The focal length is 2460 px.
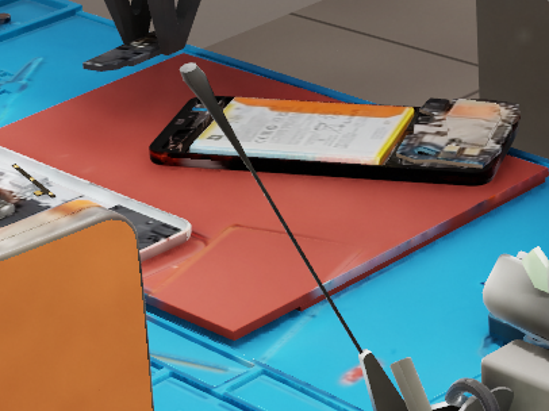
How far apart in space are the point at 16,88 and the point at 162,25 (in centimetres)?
17.6

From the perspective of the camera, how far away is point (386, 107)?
46.03 inches

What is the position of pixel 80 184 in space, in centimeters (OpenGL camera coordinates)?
(-8.9, 1.0, -112.1)

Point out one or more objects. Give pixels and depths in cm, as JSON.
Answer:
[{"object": "black loudspeaker module", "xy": [152, 46], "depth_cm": 113.4}, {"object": "phone circuit board", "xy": [475, 119], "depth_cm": 113.9}]

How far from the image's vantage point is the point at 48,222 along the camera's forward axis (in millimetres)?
703

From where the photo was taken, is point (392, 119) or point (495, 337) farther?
point (392, 119)

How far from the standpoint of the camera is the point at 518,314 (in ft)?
2.613

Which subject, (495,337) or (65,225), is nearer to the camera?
(65,225)

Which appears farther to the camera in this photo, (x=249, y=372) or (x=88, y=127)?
(x=88, y=127)

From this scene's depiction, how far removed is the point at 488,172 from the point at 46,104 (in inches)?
10.24

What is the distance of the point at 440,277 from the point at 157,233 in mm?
124

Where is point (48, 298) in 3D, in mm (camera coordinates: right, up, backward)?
(-64, -26, -699)

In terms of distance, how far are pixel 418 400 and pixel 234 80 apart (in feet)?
1.947

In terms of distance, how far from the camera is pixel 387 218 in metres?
1.078

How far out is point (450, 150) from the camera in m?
1.110

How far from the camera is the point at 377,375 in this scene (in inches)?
32.48

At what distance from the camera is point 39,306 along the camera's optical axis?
69.8 cm

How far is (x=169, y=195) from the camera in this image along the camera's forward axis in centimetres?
111.5
